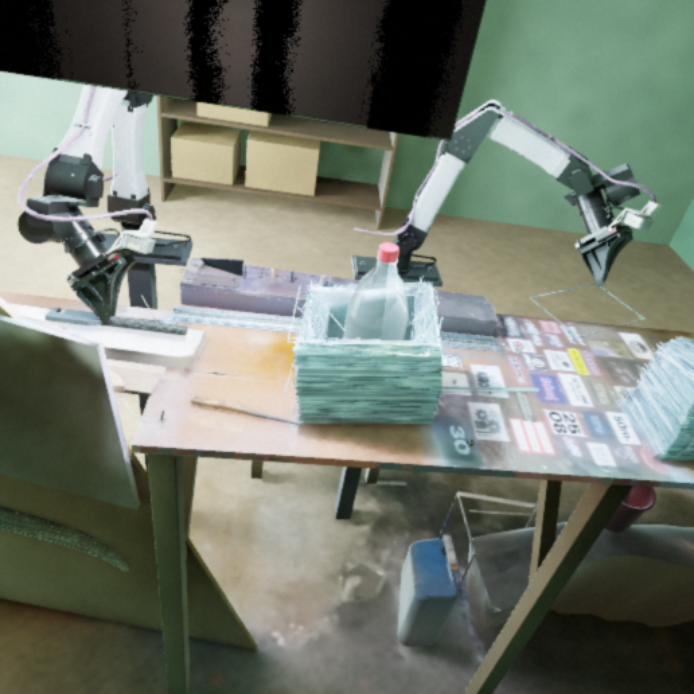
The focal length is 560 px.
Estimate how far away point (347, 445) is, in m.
0.941
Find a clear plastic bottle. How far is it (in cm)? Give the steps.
Pixel: (377, 305)
Edge pixels: (352, 296), (407, 303)
Size in the image = √((407 − 352)² + (303 − 296)²) = 55 px
True size ≈ 8.7 cm
Distance from the camera = focal length × true size ÷ size in the image = 560 × 8.7 ÷ 55 = 88.6 cm
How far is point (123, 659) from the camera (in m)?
1.526
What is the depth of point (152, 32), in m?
0.549
